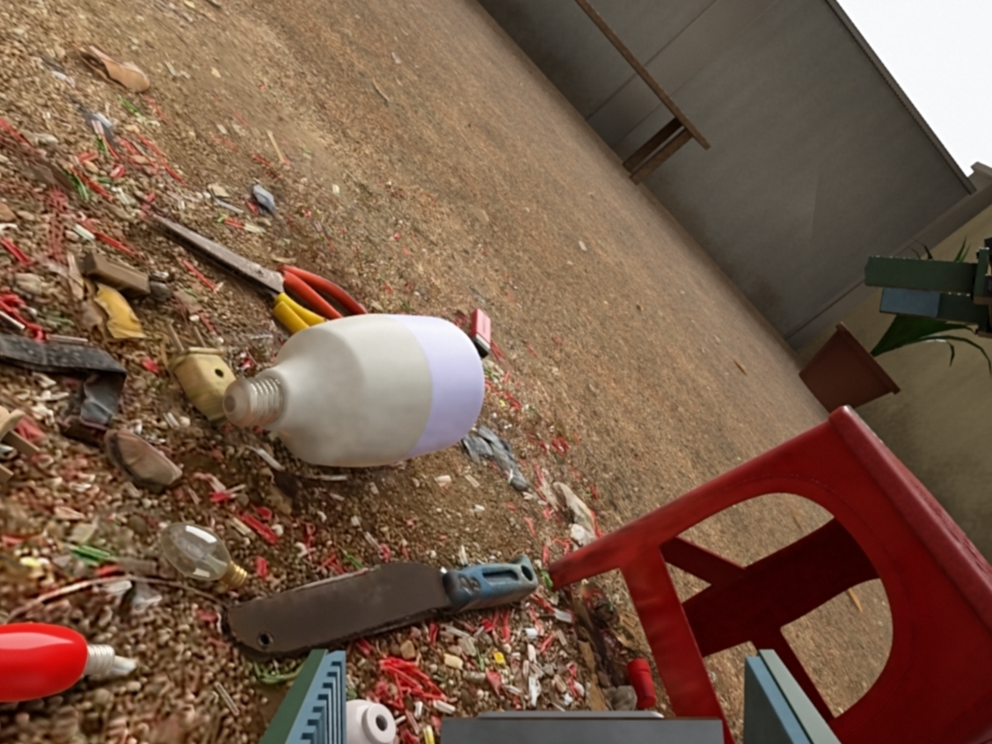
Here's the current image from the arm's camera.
Operator: Would the large white light bulb at (326, 401) make it through a 1.5 inches-wide passage?
Robot: no
Operator: Based on this photo, what's the distance between the red plastic stool at (934, 697) and the knife at (361, 604)? Don't use digits.
Robot: twelve inches
Operator: Tell me how far into the scene the large white light bulb at (326, 401) sits, measured from the camera. Don't use digits.
Robot: eighteen inches
